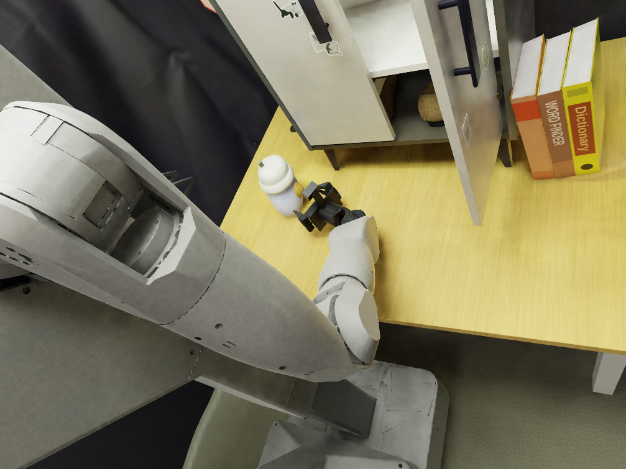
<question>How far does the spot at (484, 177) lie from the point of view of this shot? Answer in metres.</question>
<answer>0.76 m.</answer>
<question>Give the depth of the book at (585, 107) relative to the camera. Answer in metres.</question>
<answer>0.74 m.</answer>
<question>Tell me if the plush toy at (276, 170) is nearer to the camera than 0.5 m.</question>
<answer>No.</answer>
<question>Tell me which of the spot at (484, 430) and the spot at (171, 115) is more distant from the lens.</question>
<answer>The spot at (171, 115).</answer>
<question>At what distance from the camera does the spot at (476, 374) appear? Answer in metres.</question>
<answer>1.44 m.</answer>
